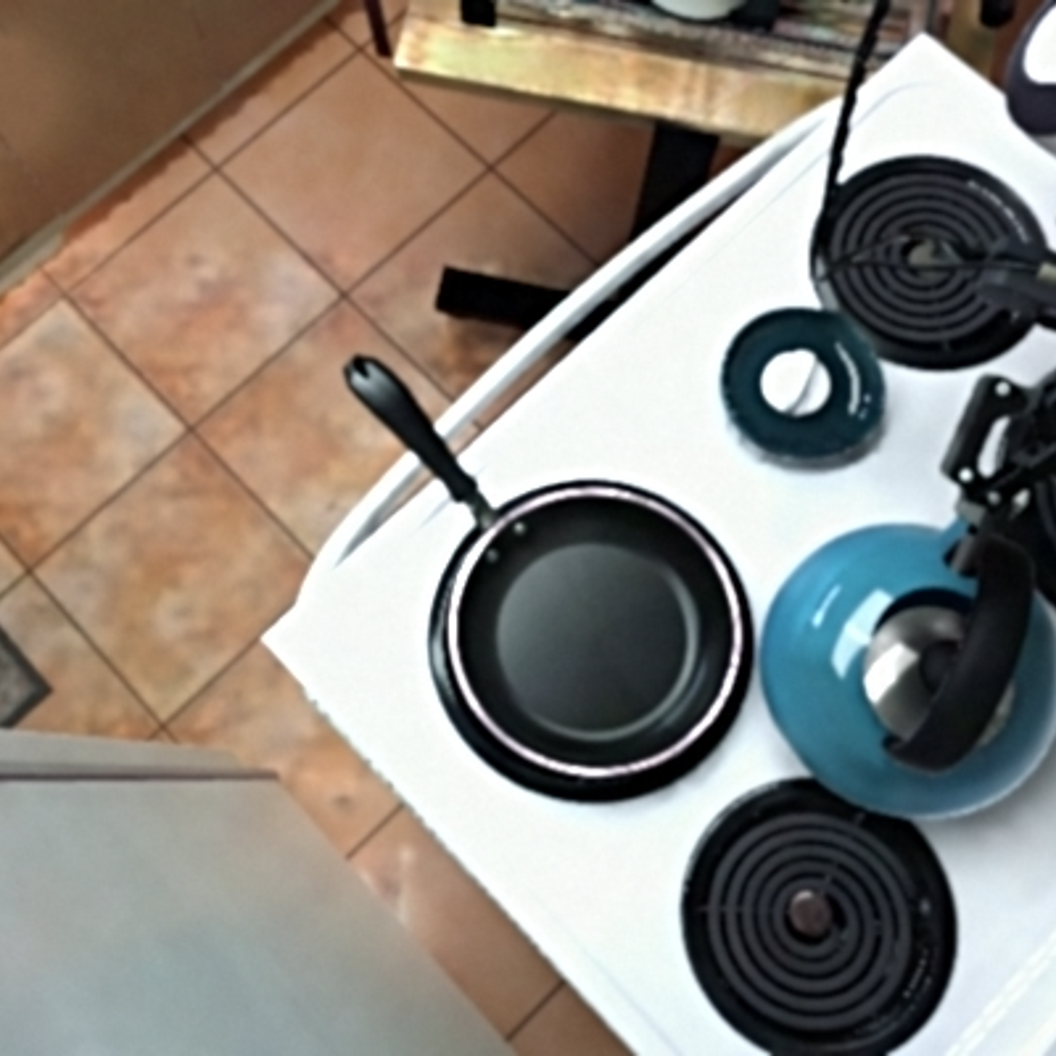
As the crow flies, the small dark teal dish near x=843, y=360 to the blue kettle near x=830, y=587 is 22 centimeters.
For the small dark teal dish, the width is 13 centimeters.
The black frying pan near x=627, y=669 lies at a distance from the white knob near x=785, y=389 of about 25 centimeters.
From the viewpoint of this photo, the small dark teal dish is 84 centimeters away.
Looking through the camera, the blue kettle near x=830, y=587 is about 72 centimeters away.
